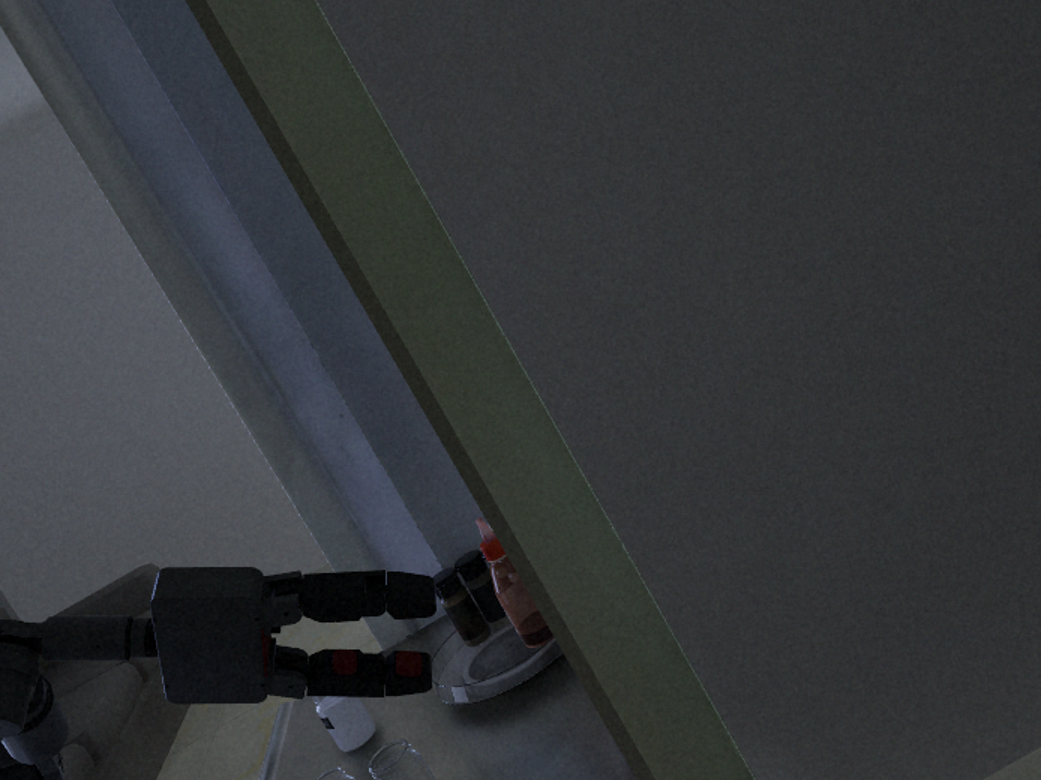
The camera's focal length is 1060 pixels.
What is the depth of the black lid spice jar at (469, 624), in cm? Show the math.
True size ~ 7.4 cm
Endpoints: (453, 595), (481, 643)
Size in the image = sqrt((481 - 453)**2 + (643 - 595)**2) = 56 px
Depth = focal length * true size / size in the image = 1060 * 7.4 / 56 = 140.1 cm
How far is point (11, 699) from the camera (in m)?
1.091
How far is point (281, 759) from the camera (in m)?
1.426
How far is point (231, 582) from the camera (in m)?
1.120
